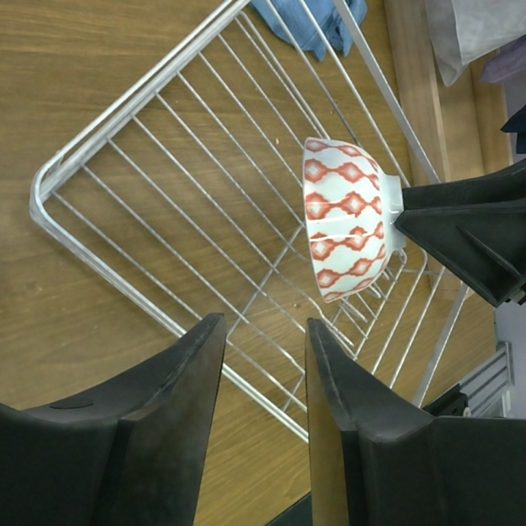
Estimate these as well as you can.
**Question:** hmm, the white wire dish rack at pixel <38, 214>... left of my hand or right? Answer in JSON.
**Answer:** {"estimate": "left"}

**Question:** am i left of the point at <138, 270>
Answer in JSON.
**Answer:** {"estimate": false}

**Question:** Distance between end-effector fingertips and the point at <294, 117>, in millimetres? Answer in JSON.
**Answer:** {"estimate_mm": 404}

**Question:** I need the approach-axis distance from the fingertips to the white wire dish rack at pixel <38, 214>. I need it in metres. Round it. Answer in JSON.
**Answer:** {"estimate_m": 0.09}

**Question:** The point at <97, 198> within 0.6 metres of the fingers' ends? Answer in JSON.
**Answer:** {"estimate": true}

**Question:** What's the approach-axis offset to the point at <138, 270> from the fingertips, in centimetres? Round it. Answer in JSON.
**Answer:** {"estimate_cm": 16}

